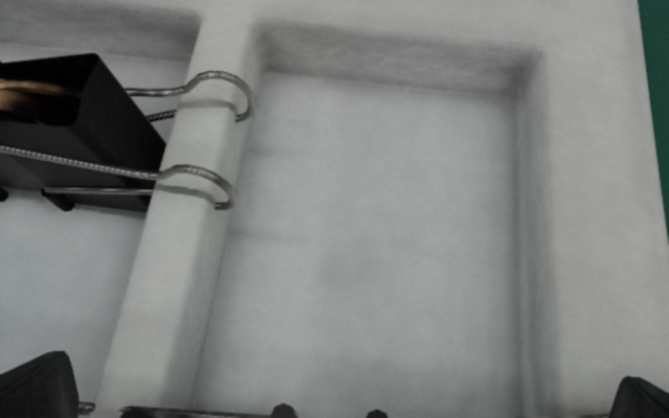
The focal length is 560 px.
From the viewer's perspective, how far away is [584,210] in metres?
0.137

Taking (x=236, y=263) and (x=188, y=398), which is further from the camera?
(x=236, y=263)

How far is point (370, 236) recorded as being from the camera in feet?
0.529

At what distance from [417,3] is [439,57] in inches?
0.67

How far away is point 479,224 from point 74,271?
4.54 inches

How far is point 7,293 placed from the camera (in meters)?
0.154

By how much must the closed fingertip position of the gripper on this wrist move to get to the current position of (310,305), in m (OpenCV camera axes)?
(-0.007, -0.006, 0.055)

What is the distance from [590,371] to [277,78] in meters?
0.125

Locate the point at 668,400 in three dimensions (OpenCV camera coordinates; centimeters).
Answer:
(5.2, 3.0, 8.7)

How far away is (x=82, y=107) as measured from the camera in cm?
12.5

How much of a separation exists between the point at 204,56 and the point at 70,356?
0.289ft

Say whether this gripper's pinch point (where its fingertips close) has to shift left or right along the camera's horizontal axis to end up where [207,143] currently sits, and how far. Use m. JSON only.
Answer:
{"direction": "left", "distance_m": 0.033}

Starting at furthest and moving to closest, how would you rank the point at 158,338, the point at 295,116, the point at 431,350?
1. the point at 295,116
2. the point at 431,350
3. the point at 158,338

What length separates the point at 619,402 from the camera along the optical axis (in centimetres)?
9.6

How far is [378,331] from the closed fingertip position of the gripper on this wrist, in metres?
0.053

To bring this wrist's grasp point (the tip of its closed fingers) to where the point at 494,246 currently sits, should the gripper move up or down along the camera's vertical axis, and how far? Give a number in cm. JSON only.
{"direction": "up", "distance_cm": 2.2}

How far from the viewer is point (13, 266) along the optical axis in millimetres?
157

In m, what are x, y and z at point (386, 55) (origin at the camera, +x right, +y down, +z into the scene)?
(0.016, -0.046, 0.170)

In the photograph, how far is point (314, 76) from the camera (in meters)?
0.184

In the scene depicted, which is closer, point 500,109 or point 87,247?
point 87,247

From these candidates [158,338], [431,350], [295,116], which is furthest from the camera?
[295,116]

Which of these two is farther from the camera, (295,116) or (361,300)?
(295,116)

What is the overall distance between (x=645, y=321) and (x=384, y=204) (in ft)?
0.240

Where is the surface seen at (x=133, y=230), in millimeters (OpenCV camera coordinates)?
(-58, 6, 162)

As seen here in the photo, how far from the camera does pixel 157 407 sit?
0.119 m

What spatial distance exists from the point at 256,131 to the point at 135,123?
0.133 ft

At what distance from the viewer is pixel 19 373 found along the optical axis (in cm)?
8.8
